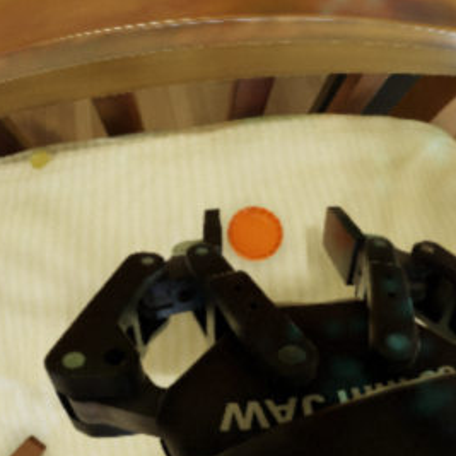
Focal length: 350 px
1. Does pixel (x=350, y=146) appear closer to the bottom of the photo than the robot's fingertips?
no
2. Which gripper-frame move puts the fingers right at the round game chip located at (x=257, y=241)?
0.4 cm to the left, 2.0 cm down, 2.1 cm forward
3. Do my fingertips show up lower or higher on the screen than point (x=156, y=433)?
higher
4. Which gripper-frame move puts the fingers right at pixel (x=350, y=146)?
7.0 cm to the right, 2.4 cm up, 7.8 cm forward
